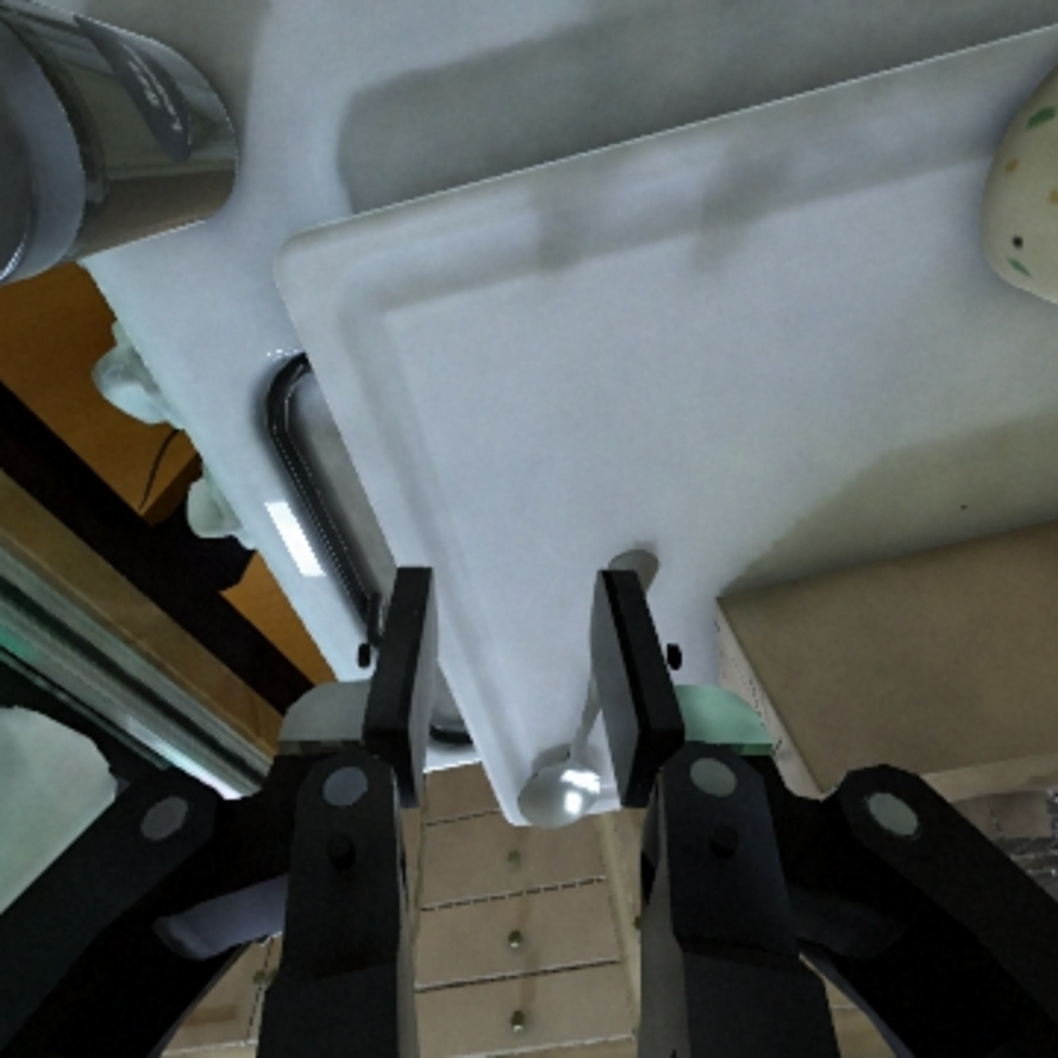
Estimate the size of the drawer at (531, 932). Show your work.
True size ≈ 46.6 cm
Edge pixels: (417, 949), (613, 920)
Size in the image = √((613 − 417)² + (949 − 920)²) = 198 px
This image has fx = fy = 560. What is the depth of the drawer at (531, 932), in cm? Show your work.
Distance = focal length × true size / size in the image = 560 × 46.6 / 198 = 131.8 cm
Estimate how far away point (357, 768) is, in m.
0.07
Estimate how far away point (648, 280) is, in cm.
14.6
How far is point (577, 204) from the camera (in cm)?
13.5
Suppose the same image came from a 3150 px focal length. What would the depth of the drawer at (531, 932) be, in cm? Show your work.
Distance = focal length × true size / size in the image = 3150 × 46.6 / 198 = 741.4 cm
